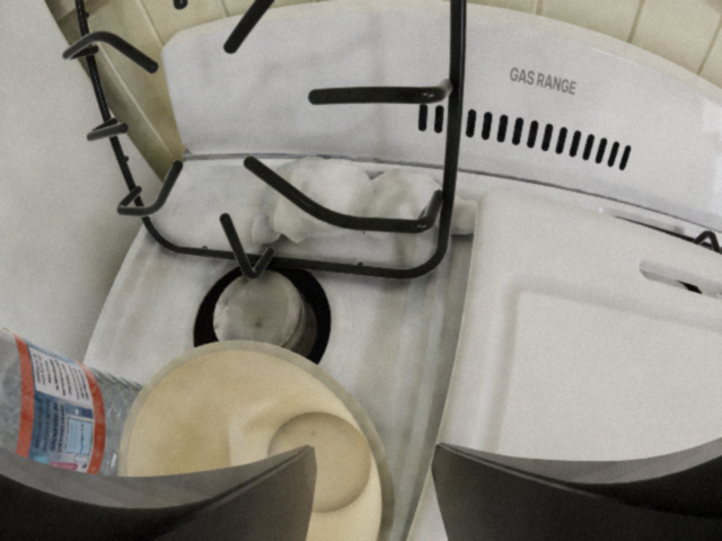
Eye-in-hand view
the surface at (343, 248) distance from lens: 23.3 centimetres.
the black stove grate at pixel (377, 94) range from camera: 10.5 centimetres.
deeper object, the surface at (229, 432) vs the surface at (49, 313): The surface at (49, 313).
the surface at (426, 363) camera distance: 17.2 centimetres.
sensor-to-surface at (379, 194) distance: 21.1 centimetres.
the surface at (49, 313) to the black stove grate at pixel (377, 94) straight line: 29.8 centimetres.
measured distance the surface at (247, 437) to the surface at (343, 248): 14.1 centimetres.
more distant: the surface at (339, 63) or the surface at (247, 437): The surface at (339, 63).
